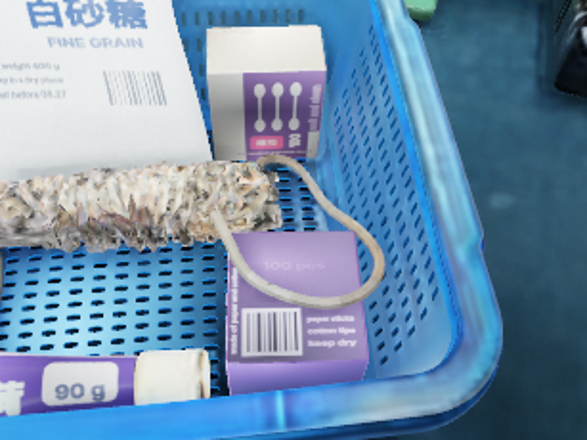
> Is pixel (217, 146) more in the foreground than the shaggy beige cylinder @ (54, 207)? (Y/N)
N
> Of pixel (130, 83) and pixel (232, 362), which lies nearer to the camera? Answer in a sentence.
Between pixel (130, 83) and pixel (232, 362), the one closer to the camera is pixel (232, 362).
> how far away is pixel (35, 173) from the camera in this shot
Report lengths in cm. A rough figure will do. Answer in a sentence.
From where the picture was taken, pixel (35, 173) is about 39 cm away.
> How far away from the viewer does pixel (461, 67) sit, in cm? A rough figure will do. Answer in a sentence.
In camera coordinates, pixel (461, 67) has a depth of 48 cm.
> distance from camera to pixel (220, 276), in cm? A rough figure will do. Answer in a sentence.
In camera coordinates, pixel (220, 276) has a depth of 37 cm.
